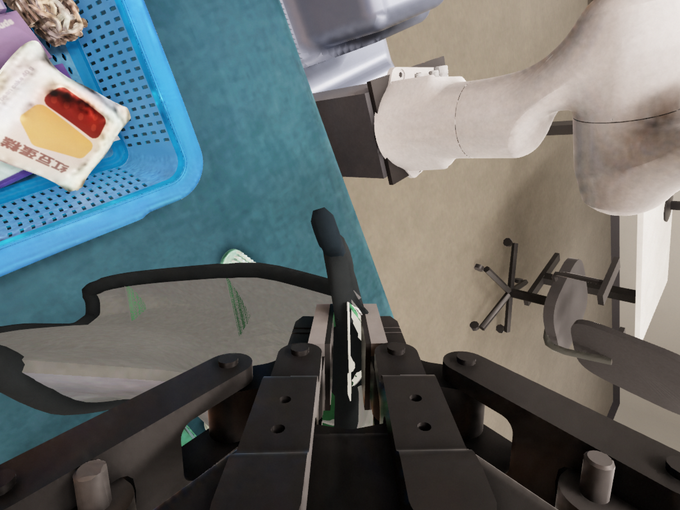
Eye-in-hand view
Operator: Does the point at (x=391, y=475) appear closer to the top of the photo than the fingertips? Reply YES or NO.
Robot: NO
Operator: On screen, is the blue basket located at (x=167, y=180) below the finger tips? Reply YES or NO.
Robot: NO
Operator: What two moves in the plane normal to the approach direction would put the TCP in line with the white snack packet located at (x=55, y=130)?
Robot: 0.234 meters to the left; 0.087 meters up
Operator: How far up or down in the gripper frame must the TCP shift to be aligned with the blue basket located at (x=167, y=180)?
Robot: 0.045 meters up
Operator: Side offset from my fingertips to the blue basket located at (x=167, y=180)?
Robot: 0.157 meters to the left
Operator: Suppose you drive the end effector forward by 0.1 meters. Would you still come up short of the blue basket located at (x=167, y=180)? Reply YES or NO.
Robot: YES
